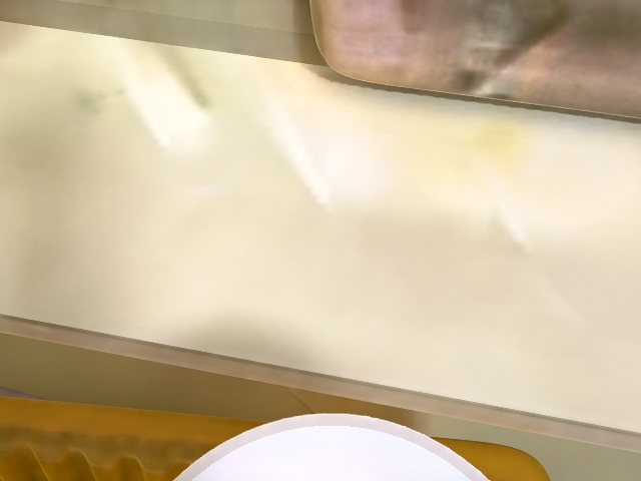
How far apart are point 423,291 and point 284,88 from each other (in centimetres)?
7.6

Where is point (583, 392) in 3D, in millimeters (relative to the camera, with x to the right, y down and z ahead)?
(60, 35, 165)

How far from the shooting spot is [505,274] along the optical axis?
0.18m

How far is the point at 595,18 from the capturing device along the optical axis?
0.553ft

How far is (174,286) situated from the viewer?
179 mm

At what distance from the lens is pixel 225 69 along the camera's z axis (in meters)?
0.22

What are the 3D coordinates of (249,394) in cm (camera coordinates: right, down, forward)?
(-2.6, 5.7, 26.8)

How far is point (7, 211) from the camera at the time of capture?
19.1 cm

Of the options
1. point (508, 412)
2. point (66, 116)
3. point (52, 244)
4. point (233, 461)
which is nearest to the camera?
point (233, 461)

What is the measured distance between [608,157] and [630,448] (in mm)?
78

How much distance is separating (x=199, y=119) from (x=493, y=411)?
0.11 metres

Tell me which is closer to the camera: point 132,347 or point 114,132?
point 132,347

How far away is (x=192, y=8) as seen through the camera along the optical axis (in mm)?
208

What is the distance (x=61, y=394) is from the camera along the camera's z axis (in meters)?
0.27

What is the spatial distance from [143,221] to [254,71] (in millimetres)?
60

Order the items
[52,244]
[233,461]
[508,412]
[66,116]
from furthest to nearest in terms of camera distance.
[66,116] → [52,244] → [508,412] → [233,461]

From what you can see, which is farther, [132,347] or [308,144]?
[308,144]

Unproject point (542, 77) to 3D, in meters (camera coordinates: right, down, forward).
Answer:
(0.058, -0.042, 0.188)

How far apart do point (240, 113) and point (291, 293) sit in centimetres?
6.0

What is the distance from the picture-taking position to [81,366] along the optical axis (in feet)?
0.90

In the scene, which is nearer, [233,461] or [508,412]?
[233,461]

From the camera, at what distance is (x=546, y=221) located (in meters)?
0.19

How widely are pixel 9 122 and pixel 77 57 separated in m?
0.03
